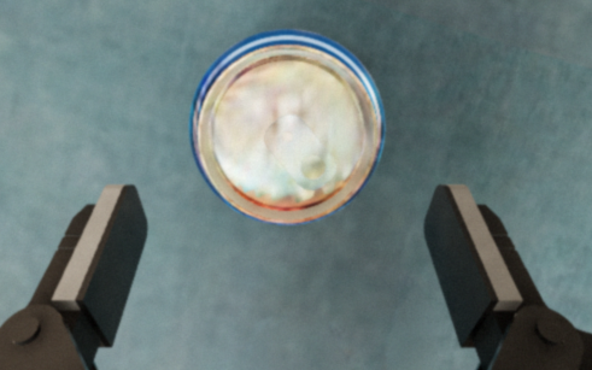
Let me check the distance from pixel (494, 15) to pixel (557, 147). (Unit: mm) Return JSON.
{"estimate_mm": 86}
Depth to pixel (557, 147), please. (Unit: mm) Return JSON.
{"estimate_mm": 239}
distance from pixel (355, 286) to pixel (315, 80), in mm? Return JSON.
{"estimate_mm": 171}
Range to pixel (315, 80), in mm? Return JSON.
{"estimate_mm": 120}
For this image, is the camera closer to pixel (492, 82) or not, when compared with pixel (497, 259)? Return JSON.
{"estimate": false}
